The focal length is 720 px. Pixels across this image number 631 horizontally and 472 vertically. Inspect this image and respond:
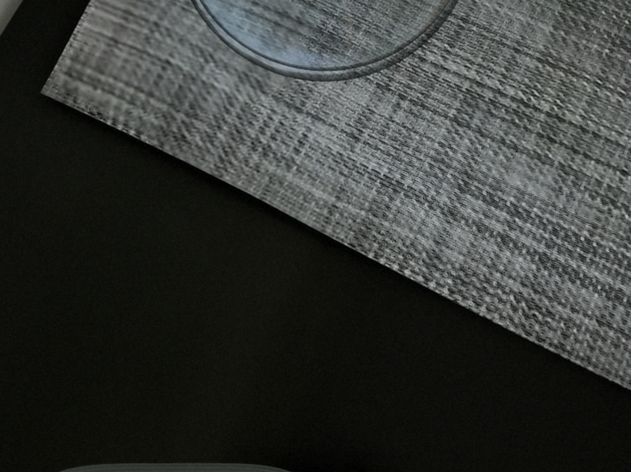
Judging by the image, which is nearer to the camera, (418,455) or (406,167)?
(418,455)

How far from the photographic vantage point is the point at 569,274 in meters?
0.228

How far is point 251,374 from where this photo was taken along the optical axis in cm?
21.8

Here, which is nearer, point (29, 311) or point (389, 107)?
point (29, 311)

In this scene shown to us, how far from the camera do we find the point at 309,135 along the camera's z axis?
0.238 metres

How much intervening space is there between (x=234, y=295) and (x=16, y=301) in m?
0.068

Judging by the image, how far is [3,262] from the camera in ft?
0.750

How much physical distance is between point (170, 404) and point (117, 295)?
38 mm

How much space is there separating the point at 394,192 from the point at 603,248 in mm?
69

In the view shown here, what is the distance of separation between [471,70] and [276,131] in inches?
2.81

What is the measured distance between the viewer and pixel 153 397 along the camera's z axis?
216 mm

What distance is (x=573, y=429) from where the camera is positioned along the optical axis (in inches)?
8.44

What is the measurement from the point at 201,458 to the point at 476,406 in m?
0.083

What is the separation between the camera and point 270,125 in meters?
0.239

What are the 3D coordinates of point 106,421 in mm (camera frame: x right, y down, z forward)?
(-62, 55, 213)

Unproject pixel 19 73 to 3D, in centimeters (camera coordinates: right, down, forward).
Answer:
(-10.2, -5.6, 25.0)

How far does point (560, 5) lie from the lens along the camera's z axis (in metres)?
0.260

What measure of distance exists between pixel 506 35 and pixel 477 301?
3.84 inches

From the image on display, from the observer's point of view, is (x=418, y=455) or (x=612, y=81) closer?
(x=418, y=455)

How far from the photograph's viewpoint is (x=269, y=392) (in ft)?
0.711

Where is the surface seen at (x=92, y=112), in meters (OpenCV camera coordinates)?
(-0.074, -0.041, 0.242)
